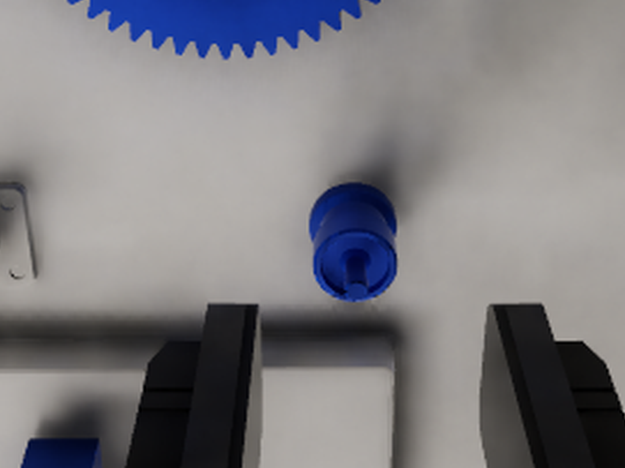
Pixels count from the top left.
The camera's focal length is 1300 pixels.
**Question:** Tell me the distance between the camera and the spot at pixel (44, 197). I need it in millimetres.
**Answer:** 203mm

**Question:** Using depth, how far is the spot at pixel (44, 197) from the blue stepped cylinder at pixel (349, 250) (millimetres)?
**Answer:** 49mm

**Question:** How much more depth does the spot at pixel (199, 321) have than the spot at pixel (227, 305) (millimetres)?
**Answer:** 46mm

**Question:** Is the gap between the camera and the spot at pixel (363, 388) smaller than 400mm? (yes/no)
**Answer:** yes

**Question:** What depth would a depth sensor at the camera report for the blue stepped cylinder at pixel (349, 250) (millimetres)?
**Answer:** 192mm

**Question:** What depth does the camera see the spot at pixel (563, 266) at (millimetres)?
**Answer:** 209mm

**Question:** What's the range from the camera to the spot at pixel (167, 81) (millimetres)?
**Answer:** 194mm

**Question:** How far would I have to move to get from the spot at pixel (167, 81) to the spot at pixel (199, 321) in a straight line (millimetres)?
**Answer:** 42mm

